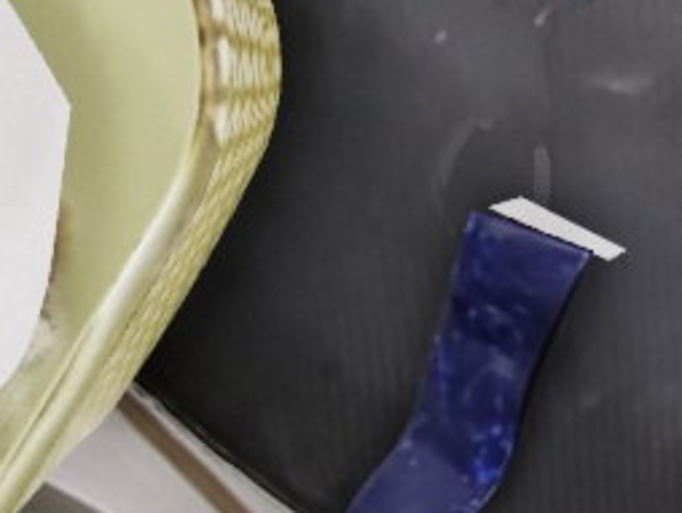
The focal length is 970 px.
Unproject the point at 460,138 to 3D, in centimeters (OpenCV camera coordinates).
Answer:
(2.2, -2.1, 17.8)

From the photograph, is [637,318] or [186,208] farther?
[637,318]

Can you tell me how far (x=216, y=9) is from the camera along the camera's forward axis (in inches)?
3.89

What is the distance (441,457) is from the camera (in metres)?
0.18

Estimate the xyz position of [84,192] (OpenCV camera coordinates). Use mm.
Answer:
(-46, -11, 187)

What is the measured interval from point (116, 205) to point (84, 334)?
93mm

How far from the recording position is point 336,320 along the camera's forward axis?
18.6 cm

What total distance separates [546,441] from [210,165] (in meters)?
0.11

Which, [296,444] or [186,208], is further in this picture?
[296,444]

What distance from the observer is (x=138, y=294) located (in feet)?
0.31

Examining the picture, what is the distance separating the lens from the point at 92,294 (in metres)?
0.19

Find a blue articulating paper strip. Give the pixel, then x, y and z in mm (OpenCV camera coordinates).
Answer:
(457, 449), at (22, 37, 181)

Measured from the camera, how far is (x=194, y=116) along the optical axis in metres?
0.10

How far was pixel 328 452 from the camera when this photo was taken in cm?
19.0

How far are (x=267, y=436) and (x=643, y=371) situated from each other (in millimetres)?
74

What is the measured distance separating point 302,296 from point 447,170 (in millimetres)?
36

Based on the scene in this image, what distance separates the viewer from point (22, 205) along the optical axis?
15.9 cm
